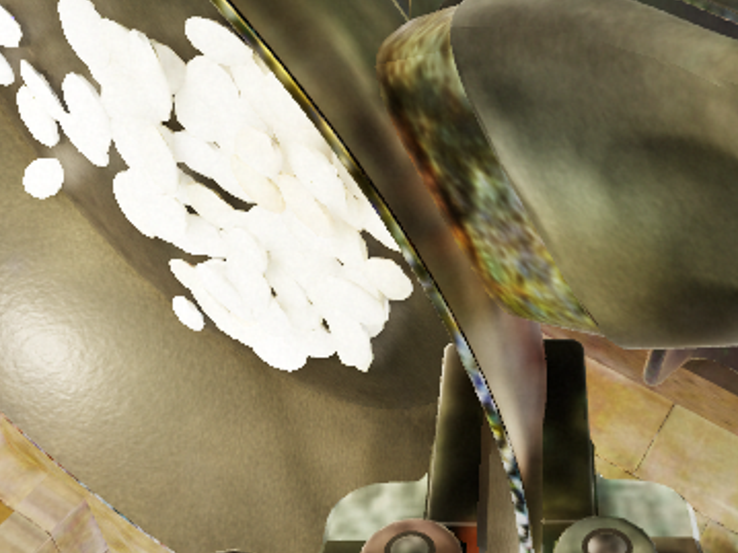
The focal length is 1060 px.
Query: Depth estimate for the white seeds @ (216, 95), please. Give it in inches. A rough figure will do.
Result: 7 inches, roughly.
Query: Depth estimate for the surface at (292, 422), please. Give it in inches. A rough figure will do.
Result: 10 inches, roughly.
Query: Depth estimate for the surface at (568, 190), please. Give it in inches. A rough figure will do.
Result: 4 inches, roughly.
Query: Depth estimate for the surface at (675, 463), please. Give it in inches. A rough figure will do.
Result: 18 inches, roughly.
Query: Depth estimate for the surface at (227, 188), please. Give it in inches. A rough figure will do.
Result: 8 inches, roughly.
